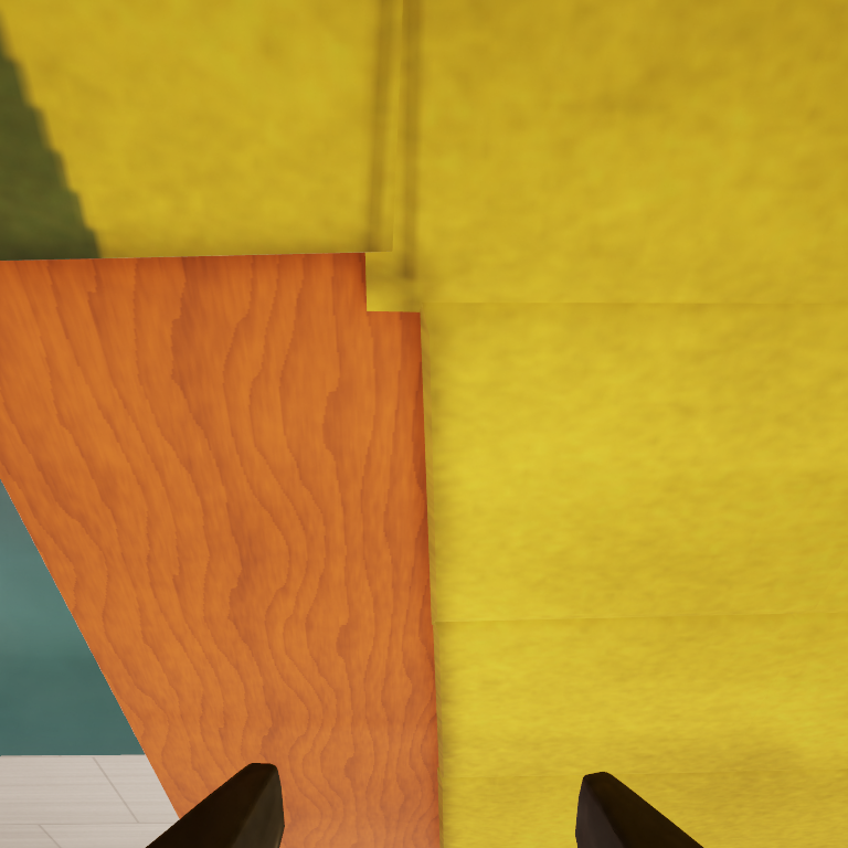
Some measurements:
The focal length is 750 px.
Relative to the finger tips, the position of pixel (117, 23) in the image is higher.
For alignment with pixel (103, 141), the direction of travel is left.
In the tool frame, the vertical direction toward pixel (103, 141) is up.
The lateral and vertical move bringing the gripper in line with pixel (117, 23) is 33 mm left and 87 mm up.
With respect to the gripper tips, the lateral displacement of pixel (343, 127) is 11 mm left.
